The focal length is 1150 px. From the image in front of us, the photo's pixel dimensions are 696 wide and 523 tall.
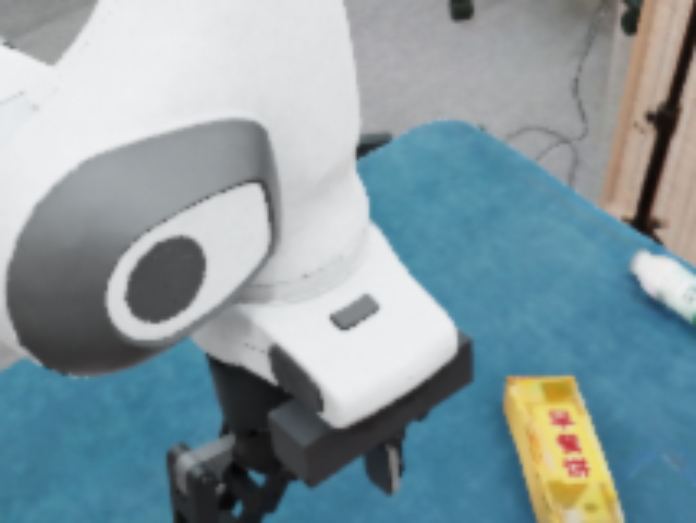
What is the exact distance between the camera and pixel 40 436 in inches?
38.95

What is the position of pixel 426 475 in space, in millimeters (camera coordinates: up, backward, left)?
(-180, -964, -65)

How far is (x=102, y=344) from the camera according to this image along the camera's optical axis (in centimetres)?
37.7

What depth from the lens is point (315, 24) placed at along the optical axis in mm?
408

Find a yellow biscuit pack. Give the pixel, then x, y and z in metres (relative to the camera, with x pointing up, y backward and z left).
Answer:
(566, 455), at (-0.156, -0.929, -0.175)

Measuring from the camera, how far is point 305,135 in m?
0.422

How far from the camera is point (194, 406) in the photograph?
1.014 meters

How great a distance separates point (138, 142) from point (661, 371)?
772mm

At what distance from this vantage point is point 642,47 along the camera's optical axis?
6.318ft

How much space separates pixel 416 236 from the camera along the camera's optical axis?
1169 mm

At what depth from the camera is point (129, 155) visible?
36.8cm

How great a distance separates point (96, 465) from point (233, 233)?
62.7cm

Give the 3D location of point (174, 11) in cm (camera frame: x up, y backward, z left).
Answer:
(8.3, -38.3, 5.8)
